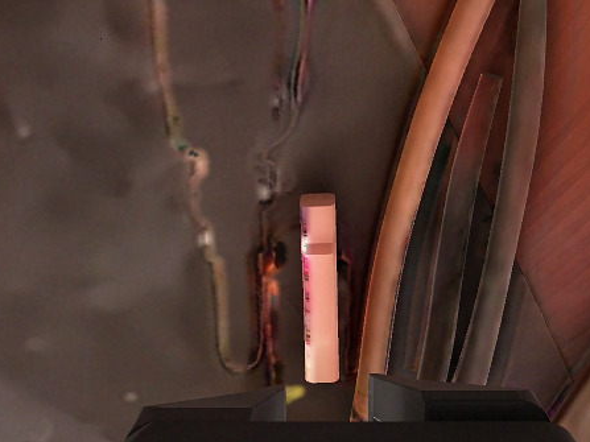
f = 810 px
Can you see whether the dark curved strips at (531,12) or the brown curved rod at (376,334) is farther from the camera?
The brown curved rod
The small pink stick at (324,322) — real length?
6.0 cm
